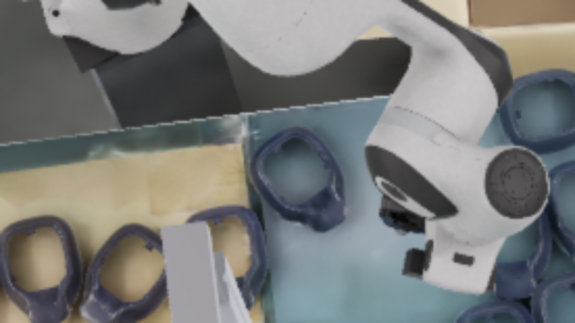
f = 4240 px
- What distance is the dark blue housing at pixel (523, 276) from the camera at? Tell me briefly.
- I'd estimate 4.51 m.
- Camera distance of the spot at (471, 232)? Tell me briefly.
- 4.17 m or so.
- Let me know the depth of the spot at (146, 51). Tell me briefly.
- Roughly 4.62 m.
- Give me the depth of the spot at (59, 13). Tell me briefly.
- About 4.62 m.
- Distance from the dark blue housing at pixel (523, 276) to the spot at (59, 13)? Tell me briefly.
- They're about 0.59 m apart.
- Give the 3D distance separating the spot at (503, 296) and the spot at (532, 217). Tell me briefly.
- Estimated: 0.40 m.
- What is the depth value of the spot at (532, 217)? Tell me briefly.
- About 4.12 m.
